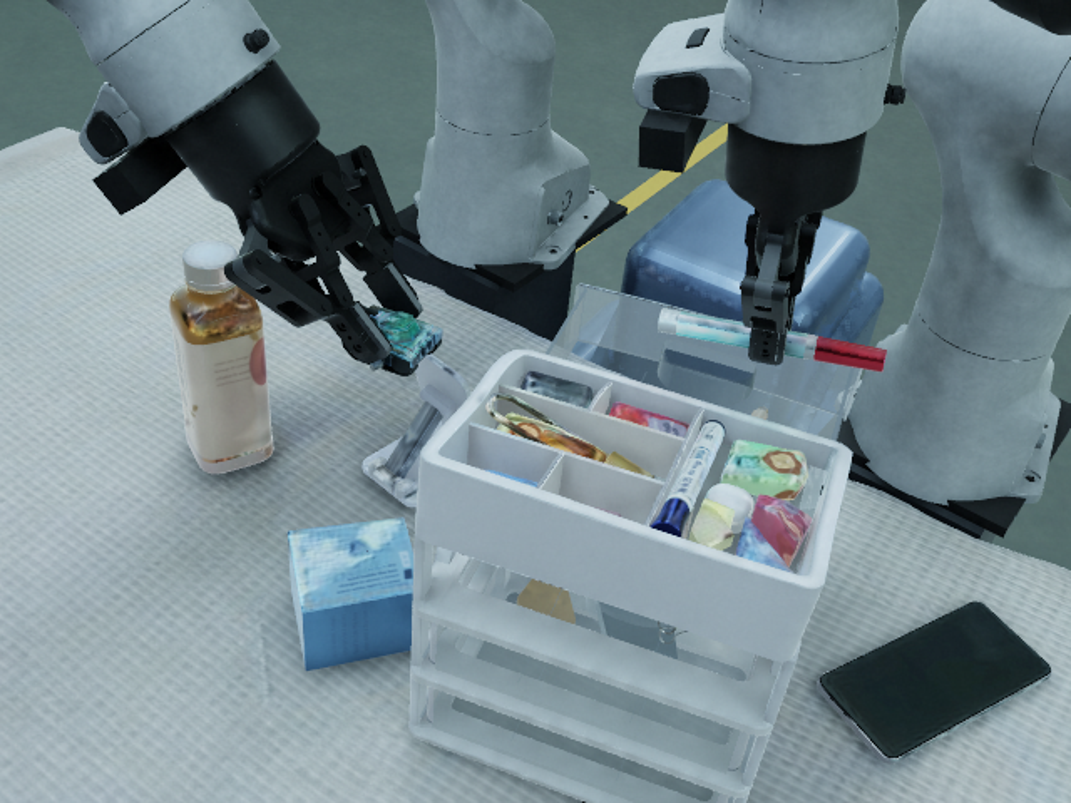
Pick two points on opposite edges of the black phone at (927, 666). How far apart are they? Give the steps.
Actual size ≈ 7.9 cm
Edge pixels: (908, 632), (961, 727)
Apparent size = √((961 − 908)² + (727 − 632)²) = 109 px
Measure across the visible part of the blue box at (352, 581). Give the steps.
Actual size ≈ 9.4 cm
Edge pixels: (346, 523), (362, 660)
Apparent size = √((362 − 346)² + (660 − 523)²) = 138 px
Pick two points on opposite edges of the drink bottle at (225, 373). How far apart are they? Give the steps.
Actual size ≈ 6.7 cm
Edge pixels: (179, 379), (265, 368)
Apparent size = √((265 − 179)² + (379 − 368)²) = 87 px
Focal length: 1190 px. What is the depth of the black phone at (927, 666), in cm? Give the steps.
Distance from the camera = focal length × actual size ÷ apparent size = 1190 × 7.9 ÷ 109 = 86.2 cm
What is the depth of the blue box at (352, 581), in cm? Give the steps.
Distance from the camera = focal length × actual size ÷ apparent size = 1190 × 9.4 ÷ 138 = 81.1 cm
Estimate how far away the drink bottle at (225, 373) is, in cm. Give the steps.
Distance from the camera = focal length × actual size ÷ apparent size = 1190 × 6.7 ÷ 87 = 91.6 cm
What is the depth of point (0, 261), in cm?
113.1
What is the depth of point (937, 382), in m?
0.93
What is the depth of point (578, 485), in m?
0.66
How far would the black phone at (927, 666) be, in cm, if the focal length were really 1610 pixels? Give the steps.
Distance from the camera = focal length × actual size ÷ apparent size = 1610 × 7.9 ÷ 109 = 116.7 cm
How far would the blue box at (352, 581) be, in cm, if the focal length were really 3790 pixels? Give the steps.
Distance from the camera = focal length × actual size ÷ apparent size = 3790 × 9.4 ÷ 138 = 258.2 cm
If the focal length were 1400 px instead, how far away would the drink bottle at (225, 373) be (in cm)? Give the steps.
Distance from the camera = focal length × actual size ÷ apparent size = 1400 × 6.7 ÷ 87 = 107.8 cm
